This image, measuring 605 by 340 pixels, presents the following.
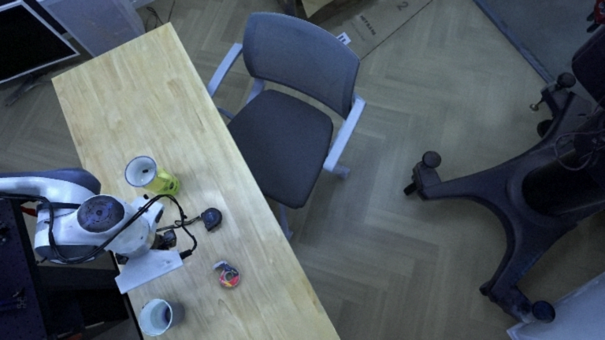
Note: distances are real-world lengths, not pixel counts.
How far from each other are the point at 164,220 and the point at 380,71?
4.860 feet

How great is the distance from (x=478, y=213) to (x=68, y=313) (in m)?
1.859

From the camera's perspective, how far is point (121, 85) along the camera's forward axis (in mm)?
1349

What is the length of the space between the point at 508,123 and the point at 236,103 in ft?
4.961

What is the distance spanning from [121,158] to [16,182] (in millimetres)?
642

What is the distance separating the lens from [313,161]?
142.8 centimetres

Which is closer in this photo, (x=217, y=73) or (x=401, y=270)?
(x=217, y=73)

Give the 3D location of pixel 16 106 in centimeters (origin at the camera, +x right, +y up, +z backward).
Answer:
(-174.7, 38.8, -216.2)

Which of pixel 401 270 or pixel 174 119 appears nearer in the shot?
pixel 174 119

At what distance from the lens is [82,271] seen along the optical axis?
1395 mm

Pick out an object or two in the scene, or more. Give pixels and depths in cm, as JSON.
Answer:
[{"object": "tape measure", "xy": [216, 219], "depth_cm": 112.2}, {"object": "screen", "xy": [26, 38], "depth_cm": 190.2}, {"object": "yellow cup", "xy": [150, 183], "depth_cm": 103.7}, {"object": "tape dispenser", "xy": [235, 279], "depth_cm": 107.7}, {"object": "office chair", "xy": [272, 152], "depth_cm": 145.9}, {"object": "gray paper cup", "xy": [159, 312], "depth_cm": 103.9}]

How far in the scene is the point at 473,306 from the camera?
1.637 m

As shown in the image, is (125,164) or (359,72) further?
(359,72)

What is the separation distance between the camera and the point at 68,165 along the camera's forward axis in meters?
2.010

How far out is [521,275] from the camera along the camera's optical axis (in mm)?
1436

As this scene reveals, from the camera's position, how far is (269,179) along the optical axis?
1.431 m

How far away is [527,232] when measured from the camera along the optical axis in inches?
58.19

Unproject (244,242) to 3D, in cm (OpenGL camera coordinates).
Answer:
(-18.5, -23.0, -112.9)
